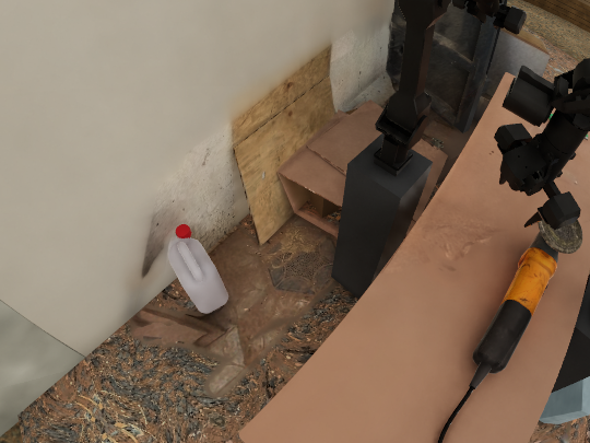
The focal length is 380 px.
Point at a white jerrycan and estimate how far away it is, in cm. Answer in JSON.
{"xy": [198, 282], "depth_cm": 100.9}
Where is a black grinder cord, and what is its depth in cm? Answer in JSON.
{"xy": [448, 423], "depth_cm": 41.5}
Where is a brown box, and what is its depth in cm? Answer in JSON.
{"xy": [313, 179], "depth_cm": 123.5}
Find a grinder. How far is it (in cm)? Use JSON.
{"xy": [543, 255], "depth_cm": 50.0}
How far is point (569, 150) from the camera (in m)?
0.370
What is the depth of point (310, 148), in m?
1.318
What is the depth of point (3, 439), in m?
0.917
